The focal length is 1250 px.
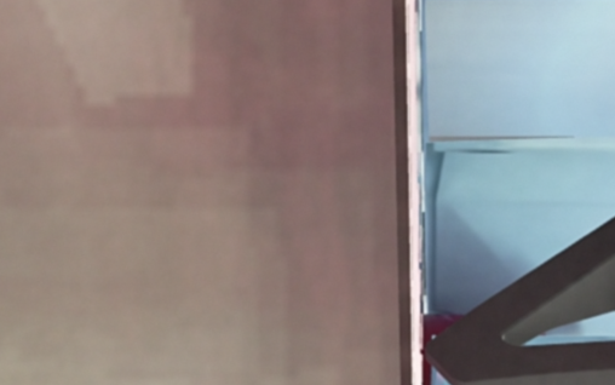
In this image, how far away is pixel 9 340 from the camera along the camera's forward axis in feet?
0.893

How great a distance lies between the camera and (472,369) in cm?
23.5

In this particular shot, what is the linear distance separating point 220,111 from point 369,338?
58 millimetres

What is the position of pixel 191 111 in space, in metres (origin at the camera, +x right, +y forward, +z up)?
(-0.023, 0.249, 0.016)

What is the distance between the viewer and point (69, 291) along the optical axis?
0.874ft

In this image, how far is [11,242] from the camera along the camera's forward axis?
263 mm

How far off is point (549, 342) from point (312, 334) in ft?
0.619

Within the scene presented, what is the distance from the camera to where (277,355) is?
26.9 centimetres

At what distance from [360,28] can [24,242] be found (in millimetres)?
83

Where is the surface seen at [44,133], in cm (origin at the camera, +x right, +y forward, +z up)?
(-5.2, 25.3, 1.2)

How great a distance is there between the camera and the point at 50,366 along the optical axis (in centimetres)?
27.4

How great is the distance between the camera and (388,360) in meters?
0.267

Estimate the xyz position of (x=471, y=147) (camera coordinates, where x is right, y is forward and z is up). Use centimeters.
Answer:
(6.7, 50.9, 1.9)

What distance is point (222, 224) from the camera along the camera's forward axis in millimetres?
258

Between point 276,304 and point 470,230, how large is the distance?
0.961 feet

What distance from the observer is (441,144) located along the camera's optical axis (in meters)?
0.508
